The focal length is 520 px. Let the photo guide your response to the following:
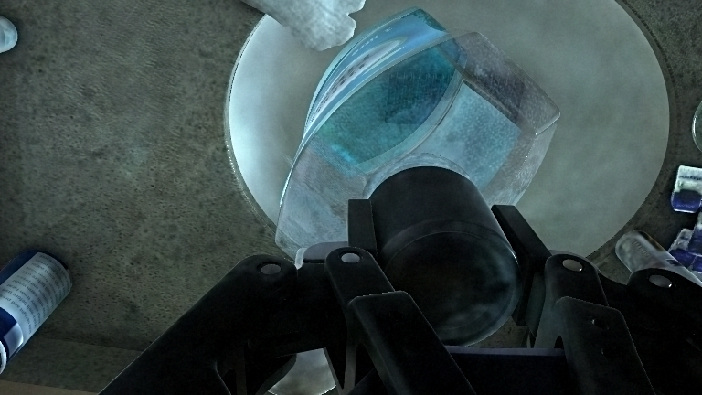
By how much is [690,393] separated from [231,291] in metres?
0.106

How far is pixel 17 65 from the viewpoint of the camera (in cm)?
45.2

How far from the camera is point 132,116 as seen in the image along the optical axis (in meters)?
0.470

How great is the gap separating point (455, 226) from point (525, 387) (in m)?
0.048

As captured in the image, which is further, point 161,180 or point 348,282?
point 161,180

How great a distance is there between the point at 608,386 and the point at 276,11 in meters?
0.403

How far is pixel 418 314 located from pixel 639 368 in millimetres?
38

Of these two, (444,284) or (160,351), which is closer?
(160,351)

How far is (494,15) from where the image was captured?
21.12 inches

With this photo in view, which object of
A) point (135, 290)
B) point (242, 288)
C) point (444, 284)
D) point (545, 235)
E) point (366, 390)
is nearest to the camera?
point (366, 390)

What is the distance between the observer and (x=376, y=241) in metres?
0.144

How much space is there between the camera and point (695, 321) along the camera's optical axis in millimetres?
110

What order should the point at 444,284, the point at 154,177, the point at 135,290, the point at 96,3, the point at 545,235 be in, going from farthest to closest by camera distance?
the point at 545,235 > the point at 135,290 > the point at 154,177 > the point at 96,3 > the point at 444,284

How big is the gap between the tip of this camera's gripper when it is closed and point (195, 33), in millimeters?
346

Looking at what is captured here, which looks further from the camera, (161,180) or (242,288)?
(161,180)

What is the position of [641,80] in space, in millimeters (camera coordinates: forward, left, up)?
(512, -285, 115)

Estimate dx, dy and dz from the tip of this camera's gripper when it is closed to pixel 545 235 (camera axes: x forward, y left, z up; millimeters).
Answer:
(441, -204, -35)

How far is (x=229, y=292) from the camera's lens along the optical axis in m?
0.108

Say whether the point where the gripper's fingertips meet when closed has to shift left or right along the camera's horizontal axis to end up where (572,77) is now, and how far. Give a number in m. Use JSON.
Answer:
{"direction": "right", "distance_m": 0.213}

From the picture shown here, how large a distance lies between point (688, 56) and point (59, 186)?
58.4cm

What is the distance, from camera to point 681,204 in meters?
0.492

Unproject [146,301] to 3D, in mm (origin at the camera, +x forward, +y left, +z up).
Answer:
(547, 214, -109)

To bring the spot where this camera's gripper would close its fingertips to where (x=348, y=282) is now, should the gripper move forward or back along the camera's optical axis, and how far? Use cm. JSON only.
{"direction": "back", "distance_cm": 5.9}

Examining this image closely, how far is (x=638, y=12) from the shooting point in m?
0.441

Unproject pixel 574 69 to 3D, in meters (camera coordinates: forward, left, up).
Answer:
(0.553, -0.237, 0.135)

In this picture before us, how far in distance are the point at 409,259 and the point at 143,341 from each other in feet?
1.683

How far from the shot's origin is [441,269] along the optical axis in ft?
0.448
